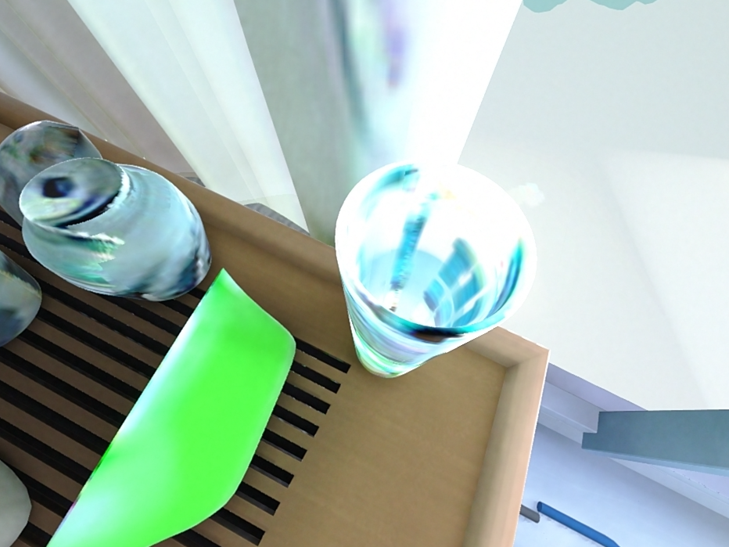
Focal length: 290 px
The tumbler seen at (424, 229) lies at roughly 88 mm from the camera.
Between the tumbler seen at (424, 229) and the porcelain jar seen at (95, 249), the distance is 119 mm.
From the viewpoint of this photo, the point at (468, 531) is 123 mm away.
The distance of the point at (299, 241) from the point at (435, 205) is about 111 mm.
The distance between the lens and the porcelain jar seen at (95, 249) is 120 mm.
